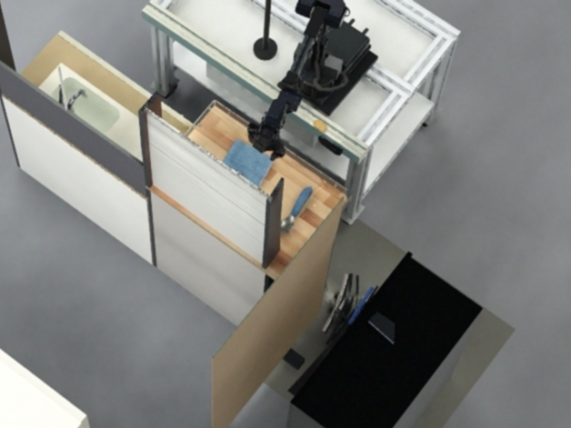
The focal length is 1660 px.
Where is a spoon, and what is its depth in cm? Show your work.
Position in the image: (305, 195)
Opposite edges: (281, 232), (311, 187)
Size in the image = √((311 - 281)² + (232 - 187)²) = 54 px
Physical size ≈ 12.7 cm
Distance = focal length × physical size / size in the image = 1660 × 12.7 / 54 = 390.4 cm
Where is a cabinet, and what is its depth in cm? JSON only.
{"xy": [65, 37], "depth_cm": 400.8}
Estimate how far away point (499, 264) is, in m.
4.260
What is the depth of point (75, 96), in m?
3.733
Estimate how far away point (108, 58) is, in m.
4.477
